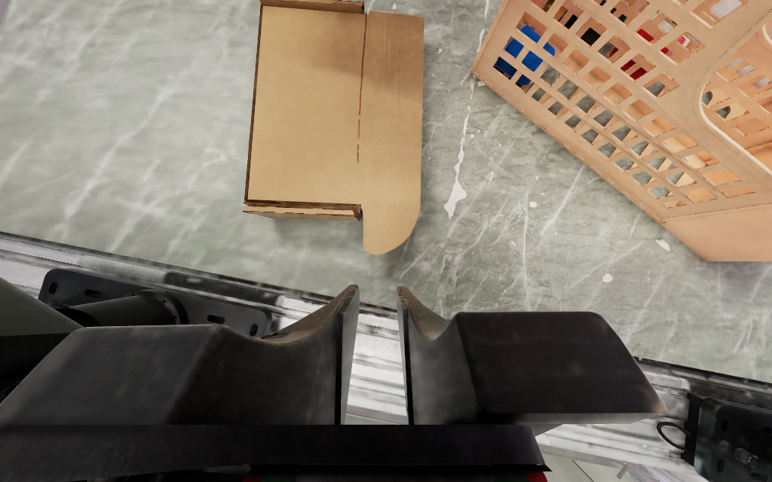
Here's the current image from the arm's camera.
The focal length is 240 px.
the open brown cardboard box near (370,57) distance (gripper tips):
19.6 centimeters
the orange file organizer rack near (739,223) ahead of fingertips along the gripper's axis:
7.1 centimeters
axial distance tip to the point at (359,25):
20.0 centimeters
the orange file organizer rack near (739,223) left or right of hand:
Right
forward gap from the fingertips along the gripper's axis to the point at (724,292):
5.7 centimeters
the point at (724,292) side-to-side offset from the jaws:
Right 35.8 centimeters
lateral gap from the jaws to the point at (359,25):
Left 1.8 centimeters
